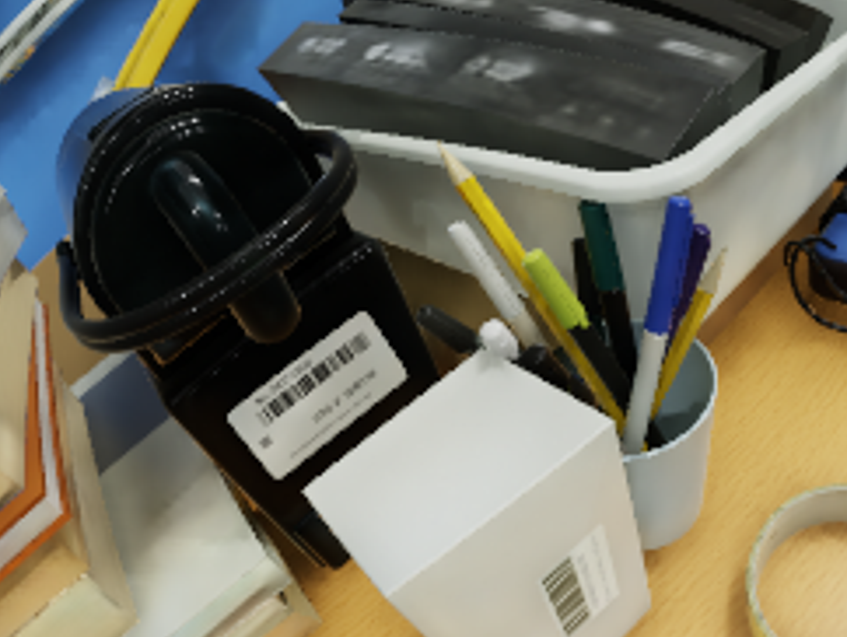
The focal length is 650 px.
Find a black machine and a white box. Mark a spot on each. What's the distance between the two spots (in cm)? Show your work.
Black machine: pixel (148, 215), depth ≈ 19.0 cm
White box: pixel (505, 460), depth ≈ 16.6 cm
Offset across the image ≈ 14.1 cm
Depth offset = 19.0 - 16.6 = 2.4 cm
Total distance = √(offset across the image² + depth offset²) = √(14.1² + 2.4²) = 14.3 cm
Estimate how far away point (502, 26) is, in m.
0.281
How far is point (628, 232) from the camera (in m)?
0.222
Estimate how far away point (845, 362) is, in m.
0.305
